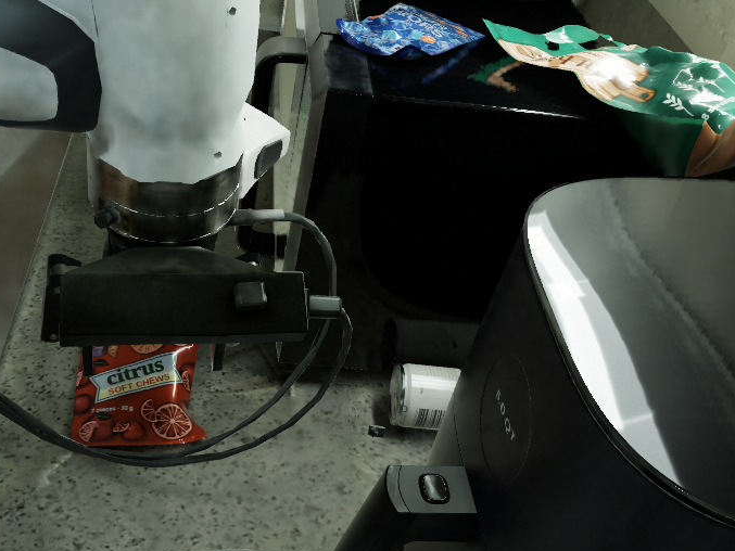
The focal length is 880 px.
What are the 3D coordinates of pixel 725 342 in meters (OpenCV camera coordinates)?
(0.167, 0.031, 0.421)

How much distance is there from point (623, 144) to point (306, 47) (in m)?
0.243

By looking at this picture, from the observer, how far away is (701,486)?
35.1cm

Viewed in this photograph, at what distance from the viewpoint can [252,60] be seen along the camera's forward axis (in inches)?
17.34

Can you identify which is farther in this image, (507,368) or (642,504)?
(507,368)

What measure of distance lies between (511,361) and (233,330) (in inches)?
5.80

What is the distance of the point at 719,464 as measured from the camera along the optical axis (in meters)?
0.361

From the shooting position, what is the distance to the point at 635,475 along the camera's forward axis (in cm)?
36.1

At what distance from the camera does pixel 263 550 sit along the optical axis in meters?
0.620

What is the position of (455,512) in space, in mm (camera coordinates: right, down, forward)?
(48, 130, 485)

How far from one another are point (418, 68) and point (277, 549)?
1.172 feet

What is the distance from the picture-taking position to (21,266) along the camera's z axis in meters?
1.273

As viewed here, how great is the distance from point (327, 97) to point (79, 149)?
1.608 ft

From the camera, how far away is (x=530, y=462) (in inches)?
16.88

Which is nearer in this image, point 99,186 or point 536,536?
point 536,536

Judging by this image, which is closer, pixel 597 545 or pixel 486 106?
pixel 597 545

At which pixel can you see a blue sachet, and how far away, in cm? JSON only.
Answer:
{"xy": [401, 40], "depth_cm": 63.7}

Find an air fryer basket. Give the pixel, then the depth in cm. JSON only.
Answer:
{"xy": [432, 549], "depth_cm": 55.4}

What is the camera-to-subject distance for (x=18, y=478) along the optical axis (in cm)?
62.5
